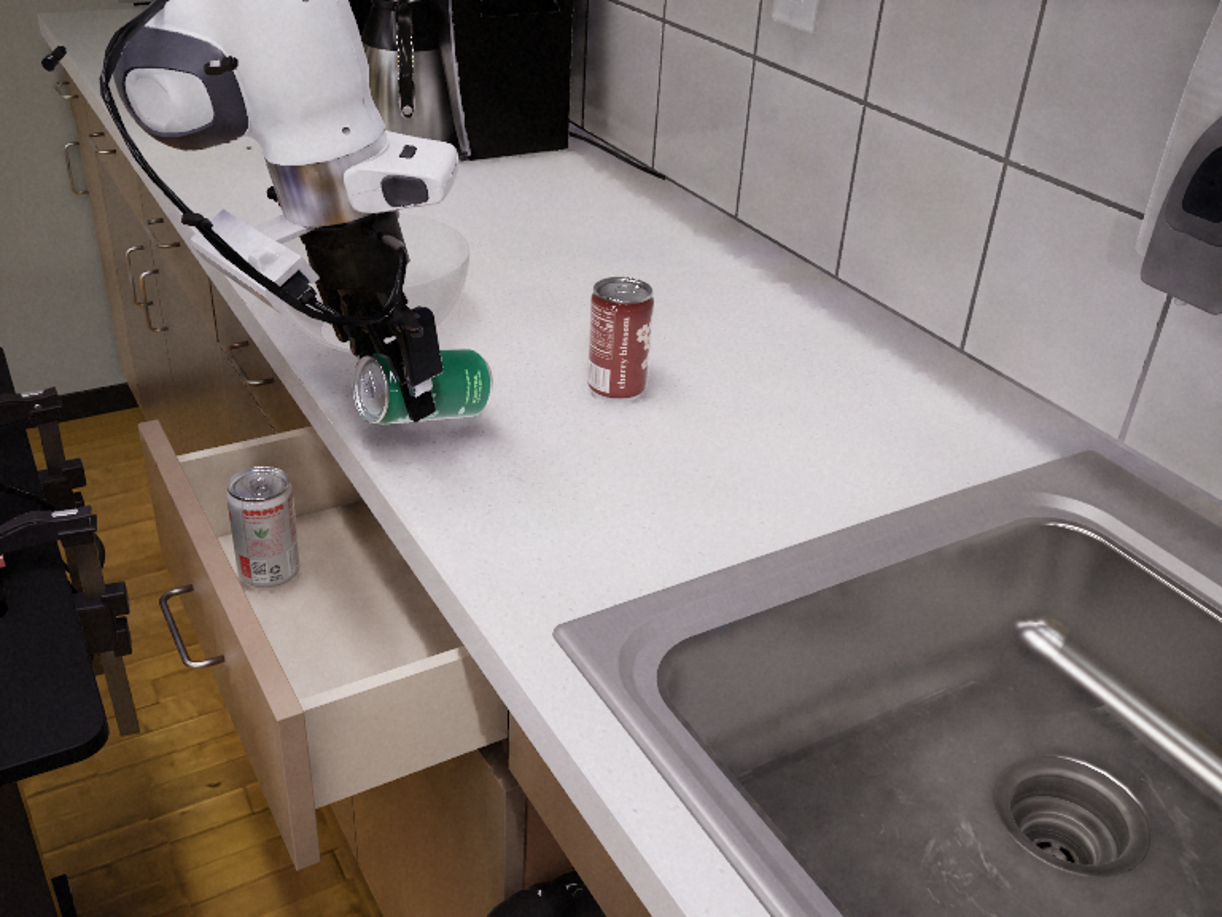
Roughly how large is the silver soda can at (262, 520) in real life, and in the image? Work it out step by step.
Physical size ≈ 11.4 cm
Edge pixels: (255, 466), (273, 588)
Apparent size = √((273 - 255)² + (588 - 466)²) = 123 px
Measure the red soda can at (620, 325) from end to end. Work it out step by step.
Physical size ≈ 11.5 cm
Edge pixels: (617, 402), (623, 277)
Apparent size = √((623 - 617)² + (402 - 277)²) = 125 px
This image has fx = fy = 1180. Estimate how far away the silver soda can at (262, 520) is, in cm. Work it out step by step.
Distance from the camera = focal length × physical size / apparent size = 1180 × 11.4 / 123 = 109.4 cm
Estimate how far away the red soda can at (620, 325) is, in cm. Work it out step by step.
Distance from the camera = focal length × physical size / apparent size = 1180 × 11.5 / 125 = 108.6 cm
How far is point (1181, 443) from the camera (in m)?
1.025
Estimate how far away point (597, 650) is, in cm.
79.8
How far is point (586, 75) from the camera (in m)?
1.755
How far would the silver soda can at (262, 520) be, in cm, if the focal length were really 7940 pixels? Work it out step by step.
Distance from the camera = focal length × physical size / apparent size = 7940 × 11.4 / 123 = 735.9 cm
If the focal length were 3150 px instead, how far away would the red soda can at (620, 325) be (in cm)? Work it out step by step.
Distance from the camera = focal length × physical size / apparent size = 3150 × 11.5 / 125 = 289.8 cm
